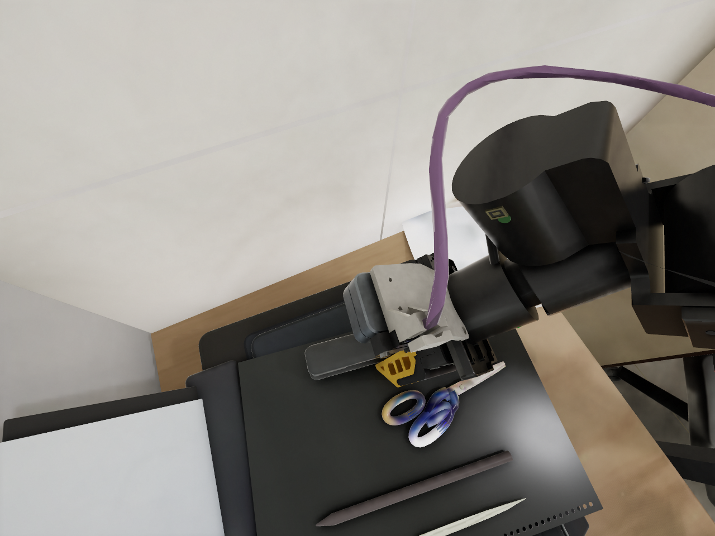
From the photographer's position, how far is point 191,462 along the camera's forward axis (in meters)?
0.27

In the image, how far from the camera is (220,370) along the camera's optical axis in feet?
1.03

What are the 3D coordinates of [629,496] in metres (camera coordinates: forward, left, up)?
(0.388, -0.352, -0.296)

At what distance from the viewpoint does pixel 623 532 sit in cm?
37.3

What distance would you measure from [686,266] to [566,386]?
14.98 inches

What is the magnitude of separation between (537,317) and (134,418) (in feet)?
1.08

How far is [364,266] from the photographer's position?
0.52 meters

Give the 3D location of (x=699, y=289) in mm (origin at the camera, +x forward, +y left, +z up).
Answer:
(134, -153, -10)

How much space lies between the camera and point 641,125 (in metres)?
0.59

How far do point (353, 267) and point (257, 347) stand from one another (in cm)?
23.5

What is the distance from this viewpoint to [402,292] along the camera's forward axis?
192mm

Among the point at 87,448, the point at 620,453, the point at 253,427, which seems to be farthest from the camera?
the point at 620,453

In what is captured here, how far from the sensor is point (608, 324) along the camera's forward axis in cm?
81.8

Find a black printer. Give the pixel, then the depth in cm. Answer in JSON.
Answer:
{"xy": [234, 478], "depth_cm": 27.6}

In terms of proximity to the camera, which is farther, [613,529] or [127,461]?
[613,529]

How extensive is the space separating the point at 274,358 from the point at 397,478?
16.2 cm

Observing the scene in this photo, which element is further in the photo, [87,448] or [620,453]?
[620,453]

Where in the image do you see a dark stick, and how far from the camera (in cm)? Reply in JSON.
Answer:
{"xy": [395, 496], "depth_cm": 26.1}

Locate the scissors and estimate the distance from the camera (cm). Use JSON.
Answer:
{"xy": [439, 415], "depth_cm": 28.6}

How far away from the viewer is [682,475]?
0.56 metres

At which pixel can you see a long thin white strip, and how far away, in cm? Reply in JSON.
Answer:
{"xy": [439, 531], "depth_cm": 25.6}
